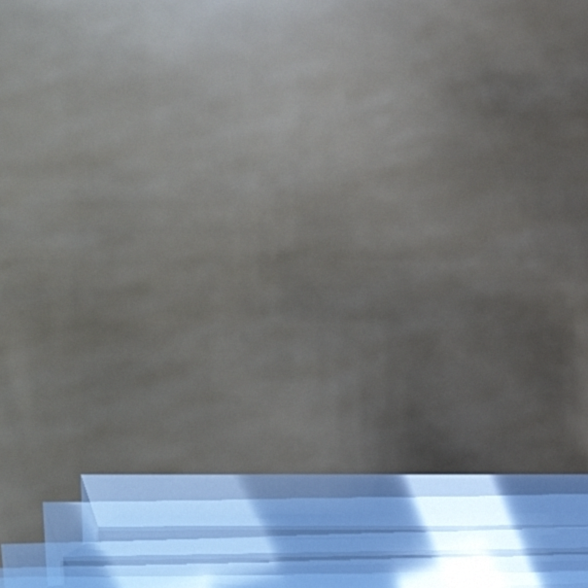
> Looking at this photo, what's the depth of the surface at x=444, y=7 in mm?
Approx. 75 mm
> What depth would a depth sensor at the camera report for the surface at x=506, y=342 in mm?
Approx. 89 mm
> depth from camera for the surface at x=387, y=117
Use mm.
Approx. 80 mm
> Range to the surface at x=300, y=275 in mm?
Approx. 88 mm
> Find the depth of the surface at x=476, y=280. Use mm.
Approx. 86 mm
